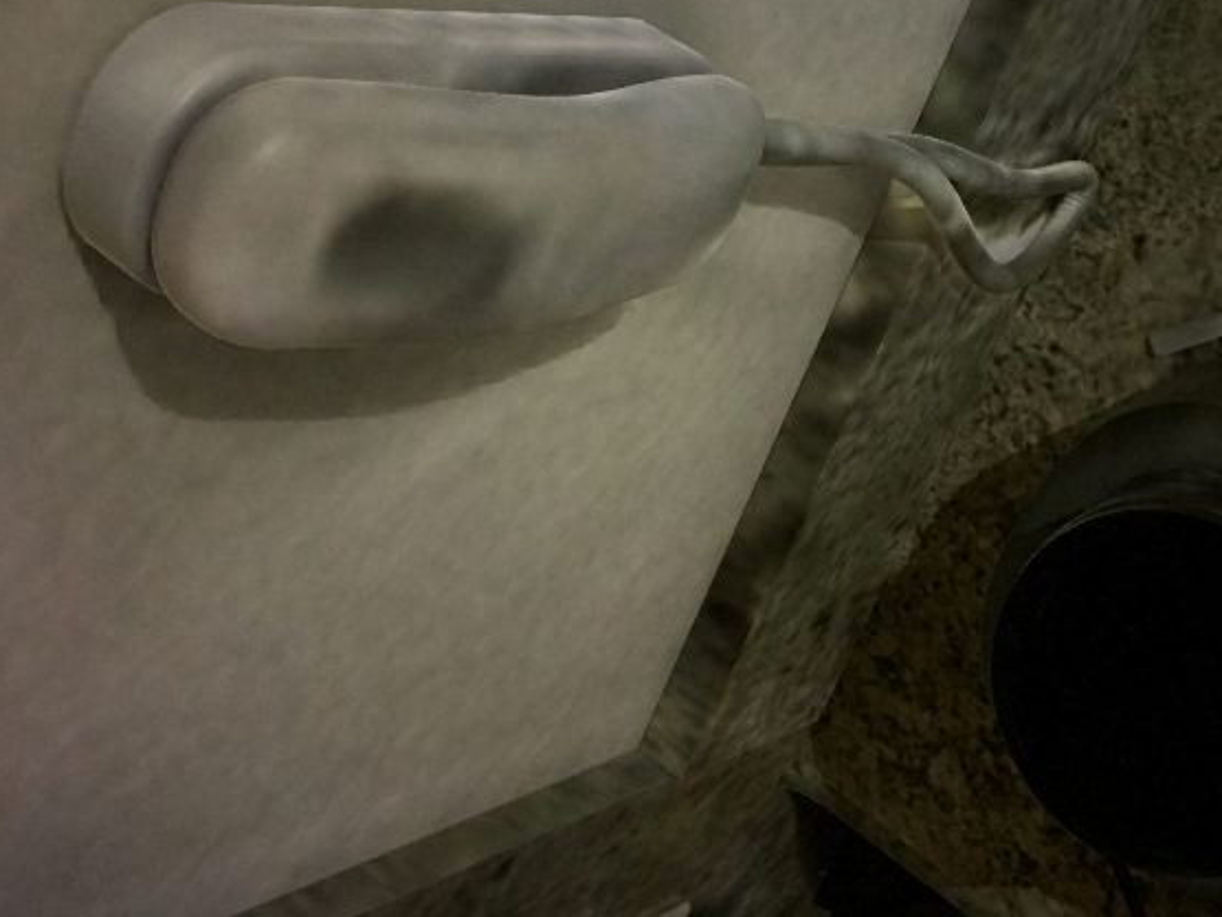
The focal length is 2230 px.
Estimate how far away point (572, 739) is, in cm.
83.3
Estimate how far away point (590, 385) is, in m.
0.702
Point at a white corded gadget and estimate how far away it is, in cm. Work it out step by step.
Location: (568, 218)
Edges: (458, 90), (460, 340)
Size in pixels = √((460 − 458)² + (340 − 90)²) = 250 px
Real size ≈ 5.9 cm
Depth = focal length × real size ÷ size in pixels = 2230 × 5.9 ÷ 250 = 52.6 cm
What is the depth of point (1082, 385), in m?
0.857
